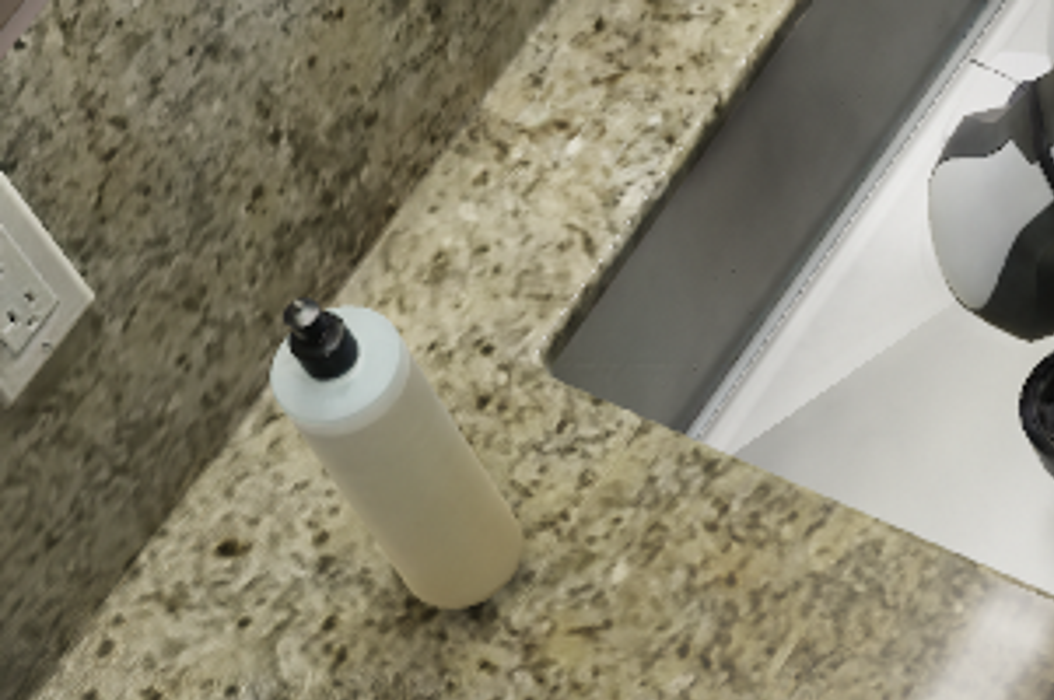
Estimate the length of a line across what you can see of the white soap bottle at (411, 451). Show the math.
Real span ≈ 6.0 cm
Opposite edges: (345, 496), (454, 423)
Span in pixels = √((454 − 345)² + (496 − 423)²) = 131 px
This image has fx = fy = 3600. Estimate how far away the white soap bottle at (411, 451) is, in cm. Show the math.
Depth = focal length × real span ÷ span in pixels = 3600 × 6.0 ÷ 131 = 164.9 cm
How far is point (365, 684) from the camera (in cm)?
171.8
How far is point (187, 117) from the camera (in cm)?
170.0
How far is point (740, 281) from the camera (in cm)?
193.1
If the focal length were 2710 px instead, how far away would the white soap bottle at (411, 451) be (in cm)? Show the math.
Depth = focal length × real span ÷ span in pixels = 2710 × 6.0 ÷ 131 = 124.1 cm
